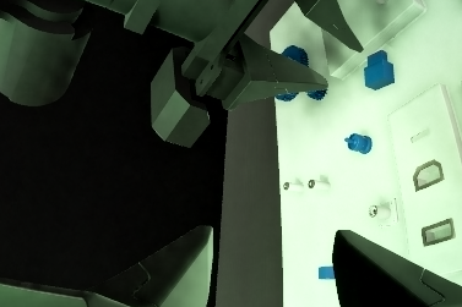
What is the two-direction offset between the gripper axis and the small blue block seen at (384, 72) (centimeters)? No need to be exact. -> Slide 9 centimeters to the right and 4 centimeters up.
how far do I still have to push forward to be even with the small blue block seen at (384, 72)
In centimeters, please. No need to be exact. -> The small blue block seen at (384, 72): 17 centimeters.
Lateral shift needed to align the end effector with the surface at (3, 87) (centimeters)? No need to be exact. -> Roughly 15 centimeters to the left.
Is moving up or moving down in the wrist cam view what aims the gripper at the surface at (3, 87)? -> Looks like up.
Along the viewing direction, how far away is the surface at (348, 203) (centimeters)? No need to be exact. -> That's 29 centimeters.
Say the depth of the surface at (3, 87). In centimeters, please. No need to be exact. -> The camera is 20 centimeters from the surface at (3, 87).
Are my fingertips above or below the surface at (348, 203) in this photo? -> The fingertips appear below the surface at (348, 203) in the photo.
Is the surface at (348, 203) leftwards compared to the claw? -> no
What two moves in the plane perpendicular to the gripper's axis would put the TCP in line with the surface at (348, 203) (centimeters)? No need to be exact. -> To line the gripper up with the surface at (348, 203) in its own frame, it should move 7 centimeters to the right and 6 centimeters down.
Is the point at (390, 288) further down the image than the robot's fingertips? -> Yes.
